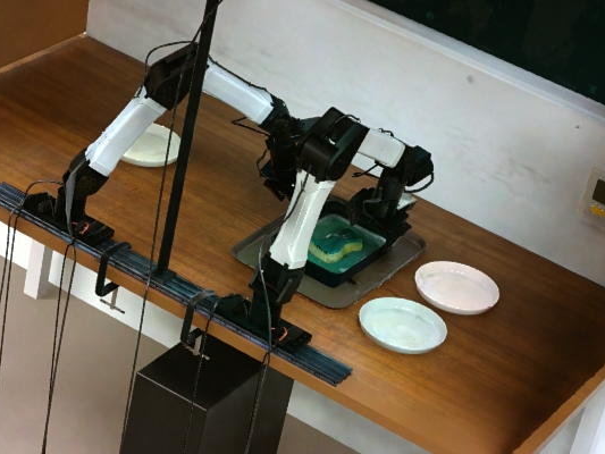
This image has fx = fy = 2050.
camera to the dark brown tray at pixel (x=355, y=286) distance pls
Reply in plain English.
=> Approximately 4.33 meters.
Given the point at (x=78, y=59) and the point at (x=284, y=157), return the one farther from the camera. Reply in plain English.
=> I think the point at (x=78, y=59).
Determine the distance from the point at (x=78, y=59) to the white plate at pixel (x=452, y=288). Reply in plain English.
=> ~1.17 meters
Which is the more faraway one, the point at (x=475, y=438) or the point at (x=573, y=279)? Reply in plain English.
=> My answer is the point at (x=573, y=279).
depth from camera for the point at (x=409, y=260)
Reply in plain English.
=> It's about 4.46 meters away.
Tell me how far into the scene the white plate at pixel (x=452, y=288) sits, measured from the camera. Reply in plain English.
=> Approximately 4.40 meters.
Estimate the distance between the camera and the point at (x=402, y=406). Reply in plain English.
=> The depth is 3.99 meters.
